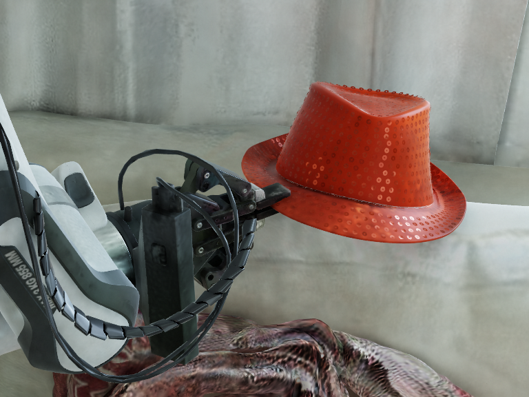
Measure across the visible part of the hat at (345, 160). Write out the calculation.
Physical span ≈ 19.3 cm
Edge pixels: (249, 147), (447, 175)
Span in pixels = √((447 - 249)² + (175 - 147)²) = 200 px
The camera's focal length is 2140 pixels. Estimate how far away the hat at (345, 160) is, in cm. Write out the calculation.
Depth = focal length × physical span / span in pixels = 2140 × 19.3 / 200 = 206.5 cm
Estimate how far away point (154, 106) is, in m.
2.25
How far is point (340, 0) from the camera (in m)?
2.15
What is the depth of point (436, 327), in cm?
196.1
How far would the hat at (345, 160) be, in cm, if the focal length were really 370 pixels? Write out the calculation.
Depth = focal length × physical span / span in pixels = 370 × 19.3 / 200 = 35.7 cm
